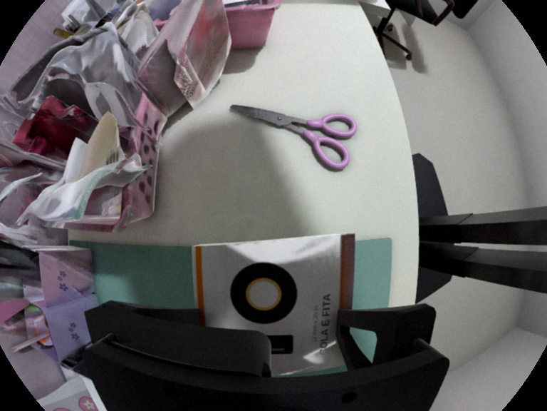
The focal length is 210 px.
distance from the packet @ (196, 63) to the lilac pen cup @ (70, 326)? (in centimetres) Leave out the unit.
33.3
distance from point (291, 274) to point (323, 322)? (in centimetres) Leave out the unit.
4.2
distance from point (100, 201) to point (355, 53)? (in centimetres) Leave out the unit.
41.0
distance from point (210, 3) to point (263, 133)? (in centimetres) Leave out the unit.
15.1
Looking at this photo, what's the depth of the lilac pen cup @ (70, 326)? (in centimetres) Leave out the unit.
13.5
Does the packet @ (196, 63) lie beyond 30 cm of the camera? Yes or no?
No
